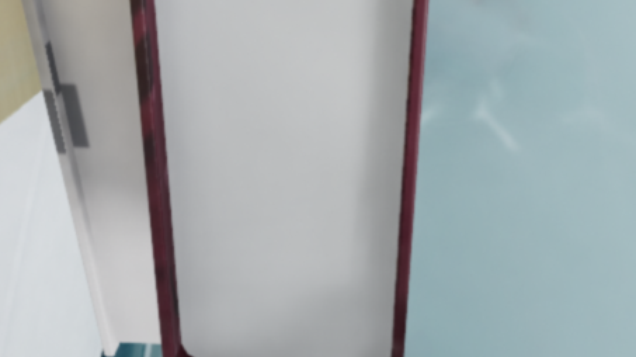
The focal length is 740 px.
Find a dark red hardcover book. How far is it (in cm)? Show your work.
Location: (274, 166)
Endpoints: (139, 99), (422, 99)
Size in the image = 422 − 139 = 283 px
Physical size ≈ 4.1 cm
Depth = focal length × physical size ÷ size in the image = 740 × 4.1 ÷ 283 = 10.7 cm
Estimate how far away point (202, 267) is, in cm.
12.6
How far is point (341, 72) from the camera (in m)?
0.111
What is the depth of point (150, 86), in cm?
10.8
